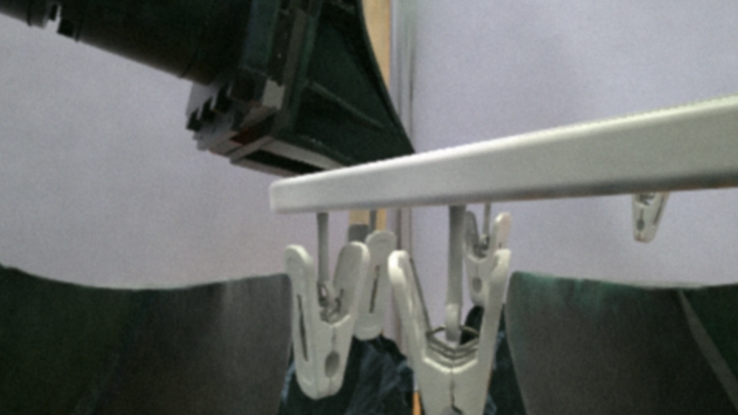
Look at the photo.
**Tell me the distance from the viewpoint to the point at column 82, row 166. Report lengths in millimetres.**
532 millimetres

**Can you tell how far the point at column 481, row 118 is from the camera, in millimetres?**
844 millimetres

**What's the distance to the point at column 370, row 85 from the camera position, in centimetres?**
24.0 centimetres

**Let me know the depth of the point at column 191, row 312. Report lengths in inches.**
2.3 inches

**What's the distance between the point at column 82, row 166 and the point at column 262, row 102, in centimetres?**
42.0 centimetres

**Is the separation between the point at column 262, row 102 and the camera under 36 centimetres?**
yes

